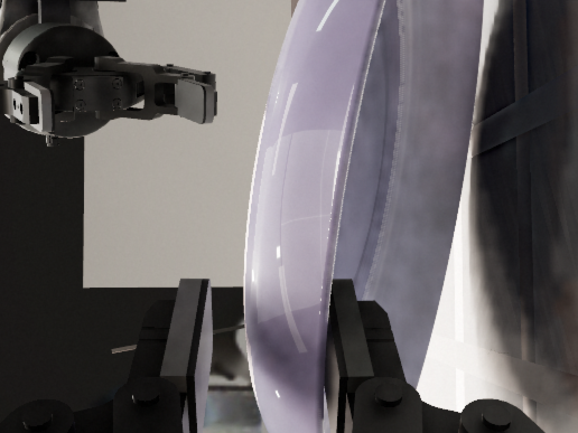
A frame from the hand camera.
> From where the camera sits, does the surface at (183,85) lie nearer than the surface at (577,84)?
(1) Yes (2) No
(2)
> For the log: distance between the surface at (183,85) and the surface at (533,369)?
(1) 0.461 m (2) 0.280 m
(2)
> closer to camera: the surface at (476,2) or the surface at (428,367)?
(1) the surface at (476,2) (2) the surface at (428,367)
(1)
